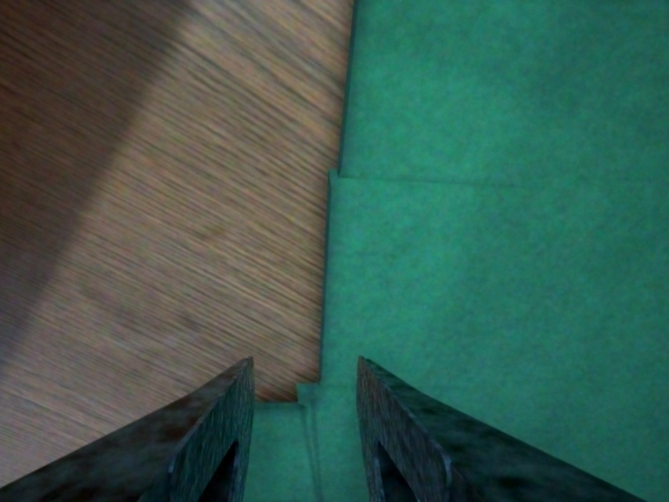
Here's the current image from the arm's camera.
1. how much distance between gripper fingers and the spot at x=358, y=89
The straight-line distance between the gripper tips and the spot at x=358, y=89 is 8.4 centimeters.
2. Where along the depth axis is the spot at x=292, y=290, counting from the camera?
The spot at x=292, y=290 is at a depth of 13.2 centimeters.
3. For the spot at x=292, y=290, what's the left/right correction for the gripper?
To be in line with the spot at x=292, y=290, the fingertips should slide 0.5 centimeters left.
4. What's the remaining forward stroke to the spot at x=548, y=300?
The forward offset of the spot at x=548, y=300 from the gripper's fingertips along the tool axis is 2.4 centimeters.
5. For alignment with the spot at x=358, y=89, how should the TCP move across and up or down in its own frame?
In gripper coordinates, pointing the fingers straight at the spot at x=358, y=89 calls for a shift of 1.5 centimeters right and 7.9 centimeters up.
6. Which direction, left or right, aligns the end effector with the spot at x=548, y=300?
The spot at x=548, y=300 lies to the gripper's right.
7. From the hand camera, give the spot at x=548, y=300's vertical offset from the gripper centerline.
In the end effector frame, the vertical misalignment between the approach axis and the spot at x=548, y=300 is 1.2 centimeters up.
